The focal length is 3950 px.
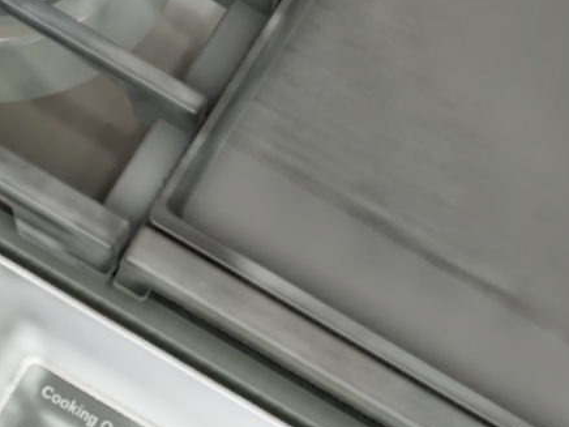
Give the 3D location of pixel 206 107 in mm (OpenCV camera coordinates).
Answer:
(-28, -39, 1450)

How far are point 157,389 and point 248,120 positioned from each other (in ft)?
0.35

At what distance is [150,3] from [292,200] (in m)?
0.12

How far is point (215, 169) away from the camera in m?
1.43

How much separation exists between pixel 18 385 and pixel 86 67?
0.494 feet

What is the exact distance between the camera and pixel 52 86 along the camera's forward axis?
58.84 inches

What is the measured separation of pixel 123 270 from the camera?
4.618 ft

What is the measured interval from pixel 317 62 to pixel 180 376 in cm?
13.2

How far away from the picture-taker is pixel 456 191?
144.7 centimetres

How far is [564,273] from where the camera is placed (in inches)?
56.80

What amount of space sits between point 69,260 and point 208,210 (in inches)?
2.08

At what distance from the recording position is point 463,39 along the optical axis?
1.47 metres

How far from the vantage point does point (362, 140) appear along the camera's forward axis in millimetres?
1448

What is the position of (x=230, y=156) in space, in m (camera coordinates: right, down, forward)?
(-0.020, -0.021, 1.434)

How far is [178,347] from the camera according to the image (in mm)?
1424

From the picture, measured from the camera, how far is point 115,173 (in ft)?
4.88

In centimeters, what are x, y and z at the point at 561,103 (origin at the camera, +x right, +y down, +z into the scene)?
(10.3, -4.1, 147.1)

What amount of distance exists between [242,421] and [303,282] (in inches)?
2.17
